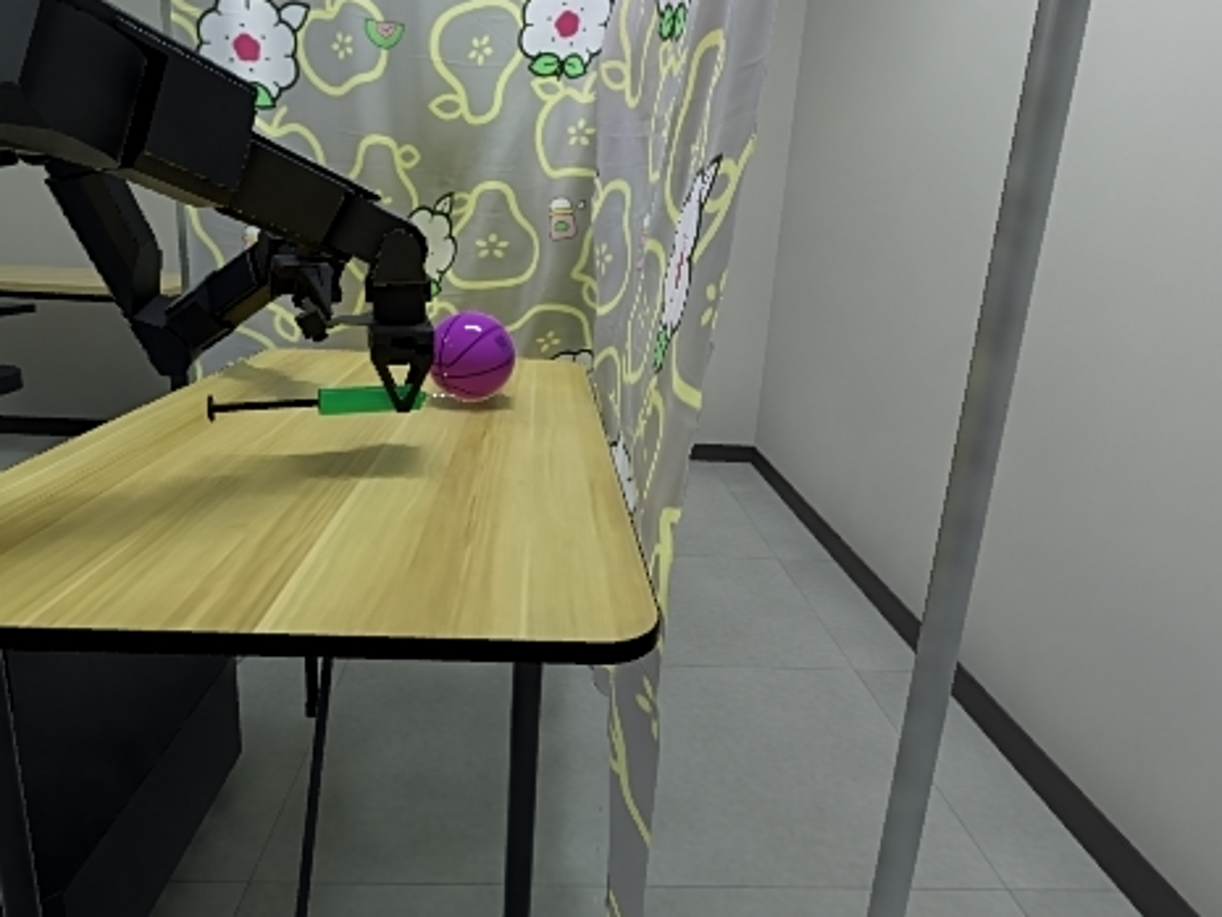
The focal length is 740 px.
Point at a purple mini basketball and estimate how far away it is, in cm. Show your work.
Location: (490, 356)
Endpoints: (471, 312), (471, 401)
Size in the image = 401 - 312 = 89 px
Real size ≈ 12.6 cm
Depth = focal length * real size / size in the image = 740 * 12.6 / 89 = 104.8 cm
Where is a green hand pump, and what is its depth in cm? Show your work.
Location: (369, 395)
Endpoints: (207, 408), (388, 398)
Size in the image = sqrt((388 - 207)^2 + (408 - 398)^2) = 181 px
Real size ≈ 18.4 cm
Depth = focal length * real size / size in the image = 740 * 18.4 / 181 = 75.2 cm
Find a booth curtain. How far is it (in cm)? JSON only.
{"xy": [692, 43], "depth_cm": 74.4}
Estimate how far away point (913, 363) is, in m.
1.94
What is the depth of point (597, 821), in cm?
127.9
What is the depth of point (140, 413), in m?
0.94
